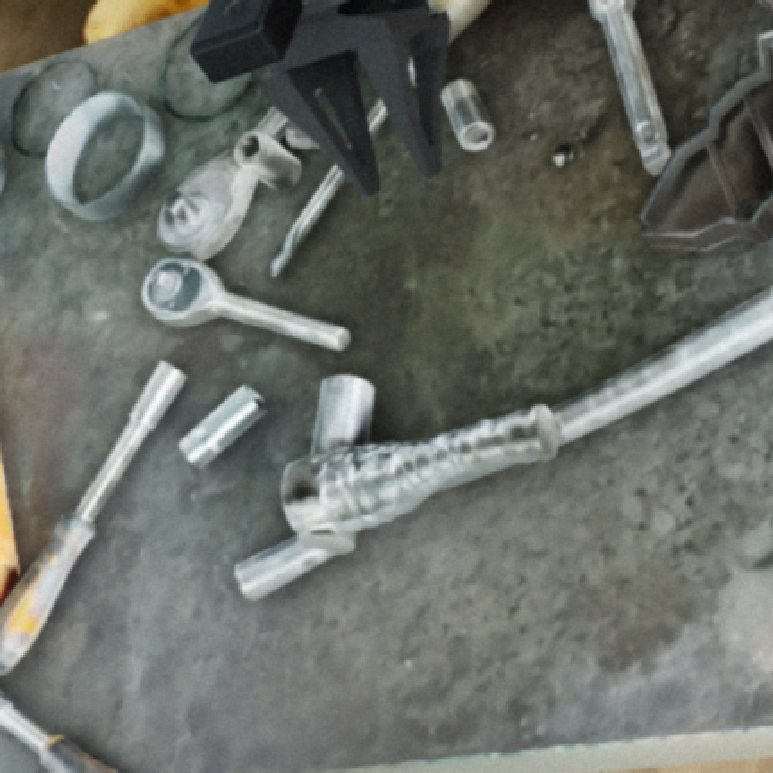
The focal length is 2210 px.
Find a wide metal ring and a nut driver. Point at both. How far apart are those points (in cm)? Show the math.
Wide metal ring: at (113, 203), depth ≈ 134.3 cm
Nut driver: at (20, 611), depth ≈ 124.0 cm
Difference in the image plane ≈ 24.1 cm
Depth difference = 134.3 - 124.0 = 10.3 cm
Straight-line distance = √(difference in the image plane² + depth difference²) = √(24.1² + 10.3²) = 26.2 cm
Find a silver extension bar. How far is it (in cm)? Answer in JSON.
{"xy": [639, 92], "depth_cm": 113.9}
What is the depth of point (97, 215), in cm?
135.5
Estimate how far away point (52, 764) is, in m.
1.191
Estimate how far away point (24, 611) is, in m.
1.240
